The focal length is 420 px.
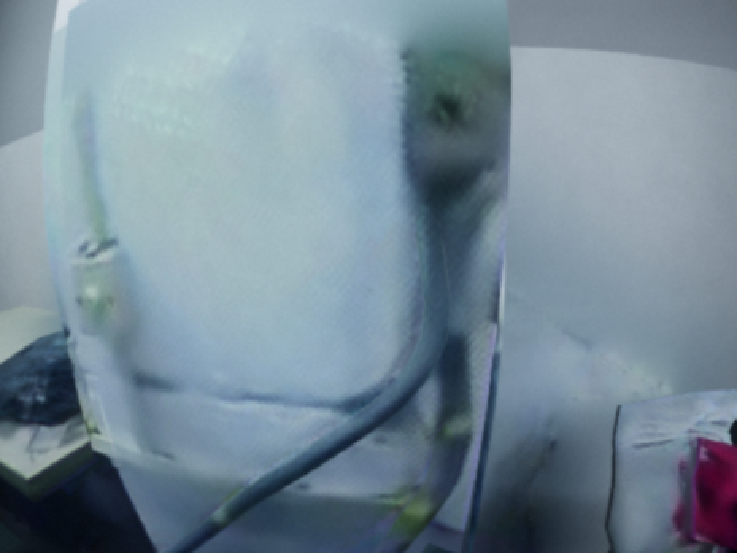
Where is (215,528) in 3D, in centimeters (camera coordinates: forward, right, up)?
(32.6, -14.4, -24.0)

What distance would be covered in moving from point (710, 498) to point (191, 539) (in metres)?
0.55

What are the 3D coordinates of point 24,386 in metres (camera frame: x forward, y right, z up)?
(0.650, -0.729, -0.243)

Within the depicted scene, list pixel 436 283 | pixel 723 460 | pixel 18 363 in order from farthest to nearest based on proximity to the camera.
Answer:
pixel 18 363 > pixel 723 460 > pixel 436 283

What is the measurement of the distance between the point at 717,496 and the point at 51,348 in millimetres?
1291

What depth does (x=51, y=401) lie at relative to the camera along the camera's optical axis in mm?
632

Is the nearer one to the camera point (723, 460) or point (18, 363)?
point (723, 460)

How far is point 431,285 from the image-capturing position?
0.26 meters

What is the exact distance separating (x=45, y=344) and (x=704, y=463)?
138.0 centimetres

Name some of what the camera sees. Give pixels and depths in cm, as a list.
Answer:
- blue-grey hose (320,447): 28.6 cm

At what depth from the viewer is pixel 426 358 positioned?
10.28 inches

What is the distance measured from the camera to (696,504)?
306 mm

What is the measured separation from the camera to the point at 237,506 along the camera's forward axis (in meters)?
0.32

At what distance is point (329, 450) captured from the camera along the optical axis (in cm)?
28.3

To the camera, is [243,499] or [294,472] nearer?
[294,472]

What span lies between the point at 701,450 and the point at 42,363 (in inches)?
48.16

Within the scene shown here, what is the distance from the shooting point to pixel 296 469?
29.0 cm

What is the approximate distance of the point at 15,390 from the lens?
636mm
